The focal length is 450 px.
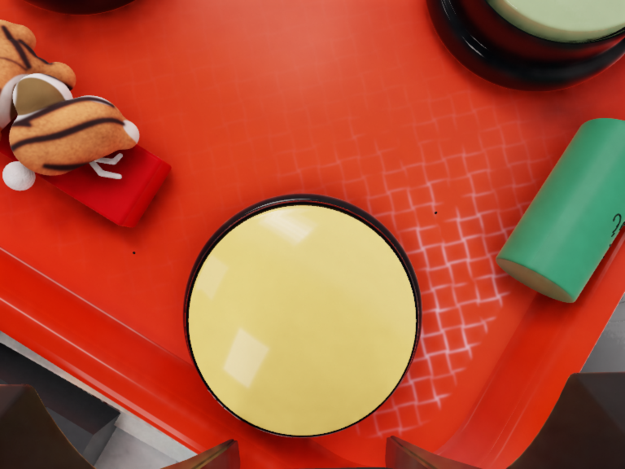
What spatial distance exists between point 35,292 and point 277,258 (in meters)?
0.10

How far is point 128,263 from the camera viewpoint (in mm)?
174

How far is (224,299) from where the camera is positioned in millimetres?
135

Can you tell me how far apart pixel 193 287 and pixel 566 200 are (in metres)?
0.13

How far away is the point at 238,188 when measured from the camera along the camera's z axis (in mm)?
176

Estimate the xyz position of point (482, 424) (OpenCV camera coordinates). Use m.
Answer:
(0.063, 0.070, 0.166)

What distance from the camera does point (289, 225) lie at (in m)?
0.14

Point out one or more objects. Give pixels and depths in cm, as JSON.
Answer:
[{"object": "orange tiger plush toy", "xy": [45, 114], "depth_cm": 14.4}, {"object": "green cylinder block", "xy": [550, 253], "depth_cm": 14.6}, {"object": "yellow button", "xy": [300, 347], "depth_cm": 13.2}]

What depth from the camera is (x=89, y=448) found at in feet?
0.55

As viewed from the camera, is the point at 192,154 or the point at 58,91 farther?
the point at 192,154

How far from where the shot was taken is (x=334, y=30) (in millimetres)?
179

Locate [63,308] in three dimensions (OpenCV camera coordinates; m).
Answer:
(-0.093, 0.028, 0.168)

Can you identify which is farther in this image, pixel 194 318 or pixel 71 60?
pixel 71 60

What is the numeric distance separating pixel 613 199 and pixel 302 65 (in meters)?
0.12

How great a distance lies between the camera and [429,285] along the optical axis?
173mm

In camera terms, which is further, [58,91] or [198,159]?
[198,159]

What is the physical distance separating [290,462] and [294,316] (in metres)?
0.07

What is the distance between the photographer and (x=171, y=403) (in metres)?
0.16
